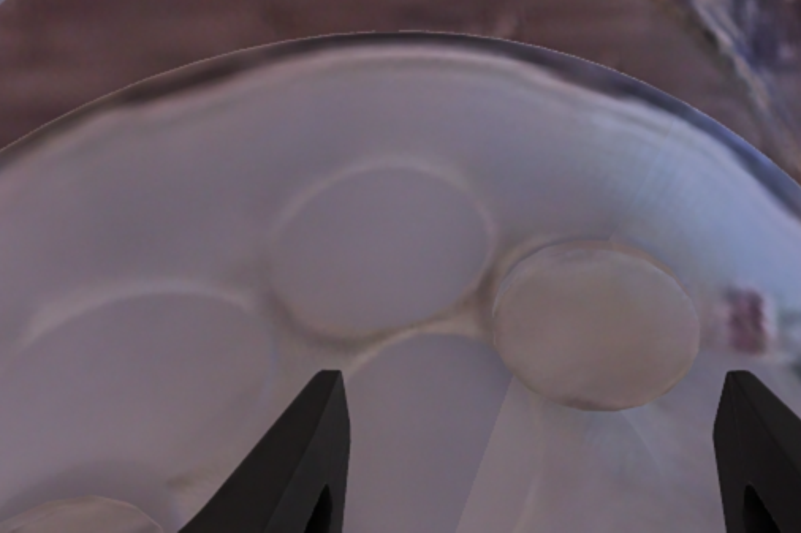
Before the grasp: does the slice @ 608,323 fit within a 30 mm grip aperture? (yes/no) no
